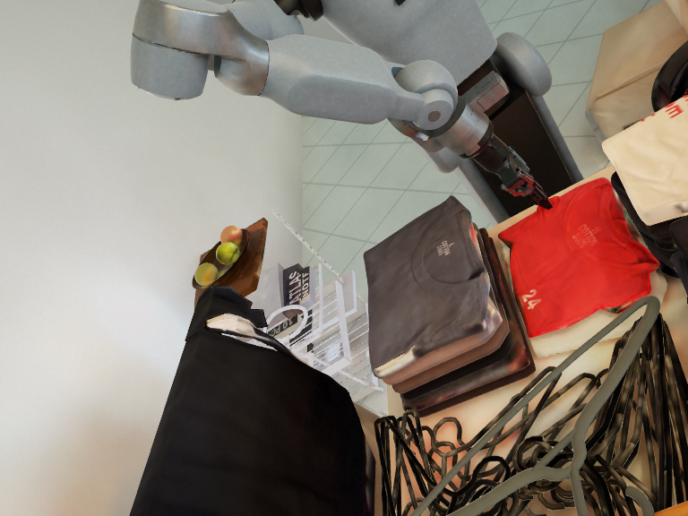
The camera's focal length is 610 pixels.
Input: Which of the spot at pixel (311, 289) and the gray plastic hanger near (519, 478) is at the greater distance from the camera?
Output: The spot at pixel (311, 289).
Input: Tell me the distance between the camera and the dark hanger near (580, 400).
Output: 763 millimeters.
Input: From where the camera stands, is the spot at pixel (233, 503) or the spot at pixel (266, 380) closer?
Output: The spot at pixel (233, 503).
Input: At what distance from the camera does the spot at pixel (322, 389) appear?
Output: 1222 millimeters.
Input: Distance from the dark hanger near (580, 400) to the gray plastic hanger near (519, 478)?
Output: 151 millimeters.
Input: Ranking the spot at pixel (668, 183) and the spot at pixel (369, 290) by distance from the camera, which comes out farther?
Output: The spot at pixel (369, 290).
